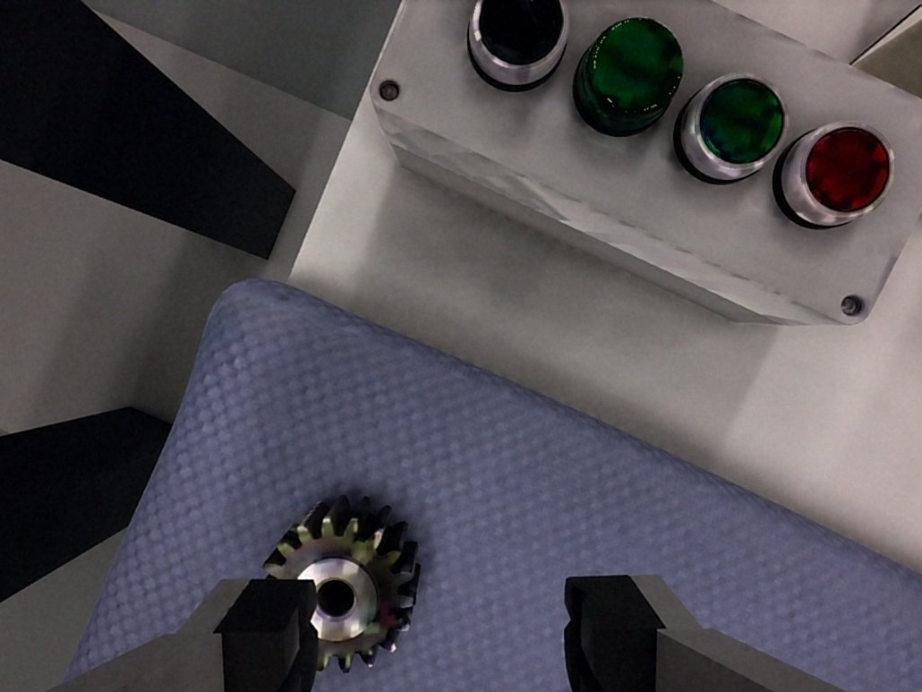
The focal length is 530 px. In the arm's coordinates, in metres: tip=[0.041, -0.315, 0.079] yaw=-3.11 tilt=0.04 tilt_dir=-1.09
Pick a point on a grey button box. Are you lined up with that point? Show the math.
Grey button box: at (653, 112)
Going straight down, the gripper lands at: (448, 464)
Offset right in the picture ≈ 0.059 m
Offset up in the picture ≈ 0.108 m
Picture right, in the arm's axes = (cos(yaw), sin(yaw)) = (cos(-3.11), sin(-3.11)) = (-1.000, -0.032)
Picture up, in the arm's axes = (-sin(yaw), cos(yaw)) = (0.032, -1.000)
Move = offset right × picture right + offset up × picture up = 0.059 × (-1.000, -0.032) + 0.108 × (0.032, -1.000) = (-0.056, -0.110) m
New position = tip + move = (0.041, -0.315) + (-0.056, -0.110) = (-0.015, -0.425) m
Length of the move = √((-0.056)² + (-0.110)²) = 0.123 m
Lined up (within 0.02 m)? 0.123 ≥ 0.02, so no
